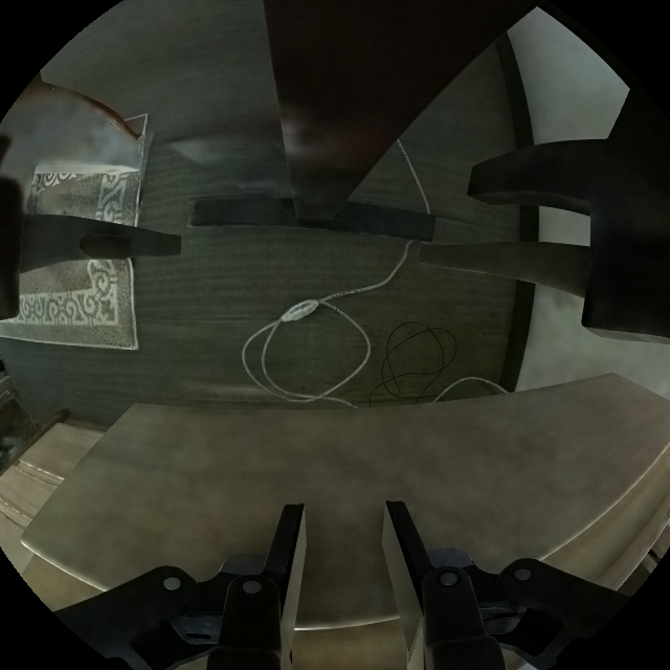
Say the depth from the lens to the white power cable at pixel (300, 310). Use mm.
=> 681 mm
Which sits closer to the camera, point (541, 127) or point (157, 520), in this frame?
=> point (157, 520)
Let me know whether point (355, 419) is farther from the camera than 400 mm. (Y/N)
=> N
